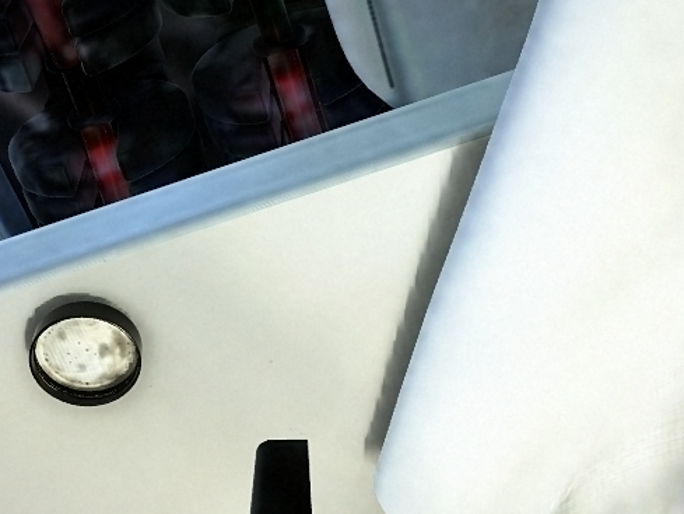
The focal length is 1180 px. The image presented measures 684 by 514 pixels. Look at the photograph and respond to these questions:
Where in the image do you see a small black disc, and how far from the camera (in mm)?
(76, 364), 540 mm

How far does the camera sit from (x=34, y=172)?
119.1cm

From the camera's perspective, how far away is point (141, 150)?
3.875ft

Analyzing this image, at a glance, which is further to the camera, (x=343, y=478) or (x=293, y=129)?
(x=293, y=129)

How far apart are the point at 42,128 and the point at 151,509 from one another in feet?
2.491

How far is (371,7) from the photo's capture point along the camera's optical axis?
0.756 m

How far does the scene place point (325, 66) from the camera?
1156 mm

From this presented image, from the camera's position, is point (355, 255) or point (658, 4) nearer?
point (658, 4)

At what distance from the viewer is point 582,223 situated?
470 mm

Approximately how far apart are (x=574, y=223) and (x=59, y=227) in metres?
0.237

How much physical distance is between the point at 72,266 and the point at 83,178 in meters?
0.740

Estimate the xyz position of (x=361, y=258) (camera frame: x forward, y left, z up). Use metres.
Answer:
(0.529, -0.009, -0.001)

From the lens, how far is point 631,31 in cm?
42.9

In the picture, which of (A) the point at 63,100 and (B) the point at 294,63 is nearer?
(B) the point at 294,63

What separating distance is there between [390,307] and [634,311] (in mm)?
108

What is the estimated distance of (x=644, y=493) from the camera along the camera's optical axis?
59.8 centimetres

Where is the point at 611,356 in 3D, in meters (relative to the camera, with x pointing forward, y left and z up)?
(0.524, -0.118, -0.044)

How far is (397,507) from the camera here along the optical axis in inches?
21.79
